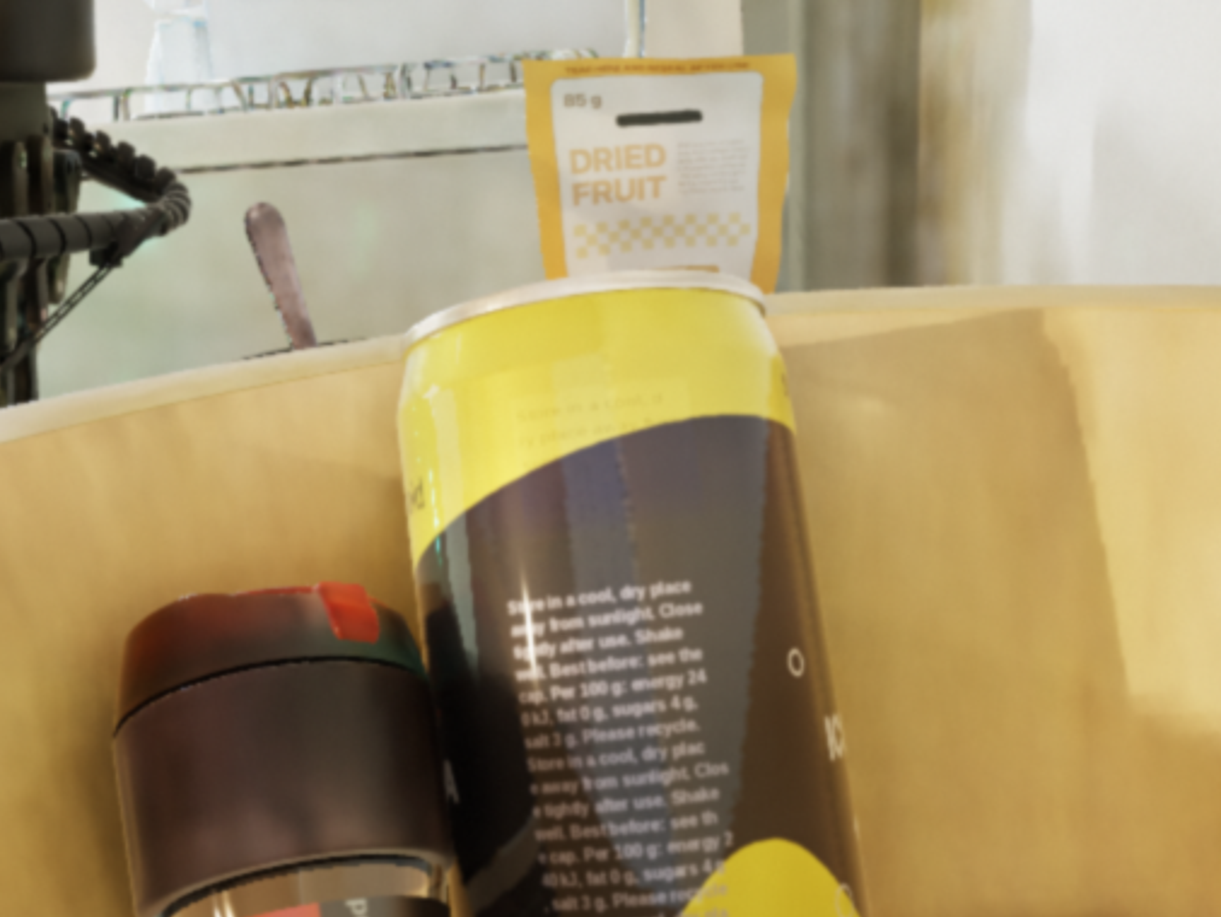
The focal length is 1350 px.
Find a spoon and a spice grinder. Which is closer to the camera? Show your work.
Spoon: pixel (281, 257), depth ≈ 45.5 cm
Spice grinder: pixel (273, 761), depth ≈ 15.8 cm
Compare the depths: 15.8 < 45.5
Closer: spice grinder
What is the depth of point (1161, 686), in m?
0.207
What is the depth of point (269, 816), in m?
0.155
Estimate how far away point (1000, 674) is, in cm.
21.7
